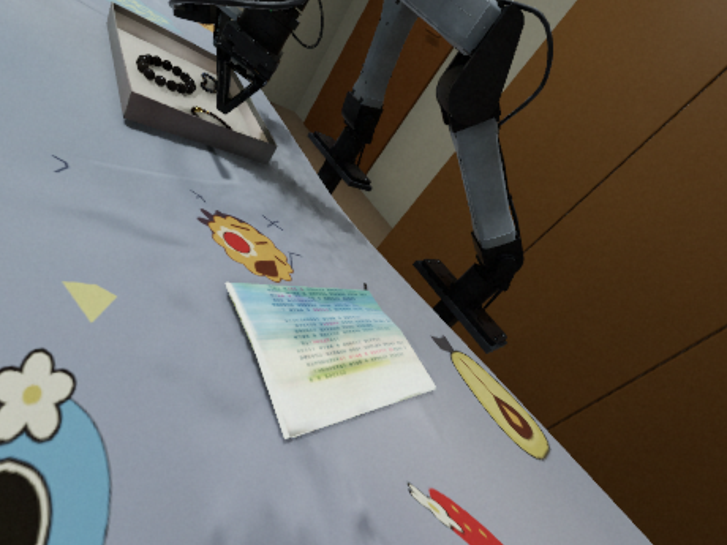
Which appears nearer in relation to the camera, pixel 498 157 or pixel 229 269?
pixel 229 269

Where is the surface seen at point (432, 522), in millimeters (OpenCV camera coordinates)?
(45, 164, 233)

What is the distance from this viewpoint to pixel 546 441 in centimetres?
40.0

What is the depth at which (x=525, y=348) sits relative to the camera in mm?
1280

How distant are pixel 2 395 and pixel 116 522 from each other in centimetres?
8.1

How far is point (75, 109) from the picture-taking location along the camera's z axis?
0.363 meters

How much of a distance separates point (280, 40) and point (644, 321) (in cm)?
121.8

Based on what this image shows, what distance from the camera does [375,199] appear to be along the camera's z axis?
2384mm

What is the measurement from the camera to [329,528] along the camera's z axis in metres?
0.194

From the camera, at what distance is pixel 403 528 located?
21.8 centimetres

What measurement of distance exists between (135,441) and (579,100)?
1456 mm

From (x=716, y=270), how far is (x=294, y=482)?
1.261m

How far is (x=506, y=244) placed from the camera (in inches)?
21.95

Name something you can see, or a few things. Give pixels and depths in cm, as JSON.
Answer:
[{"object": "large black bead bracelet", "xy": [143, 63], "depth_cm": 47.7}, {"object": "printed paper sheet", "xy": [334, 342], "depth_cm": 30.5}, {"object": "shallow open box", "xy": [128, 32], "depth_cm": 55.6}]

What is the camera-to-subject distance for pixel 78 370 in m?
0.185

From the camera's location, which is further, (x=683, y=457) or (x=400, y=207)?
(x=400, y=207)

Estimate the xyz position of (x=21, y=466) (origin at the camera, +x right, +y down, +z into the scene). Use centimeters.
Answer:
(-14.6, 8.3, 14.4)

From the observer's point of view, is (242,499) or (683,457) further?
(683,457)
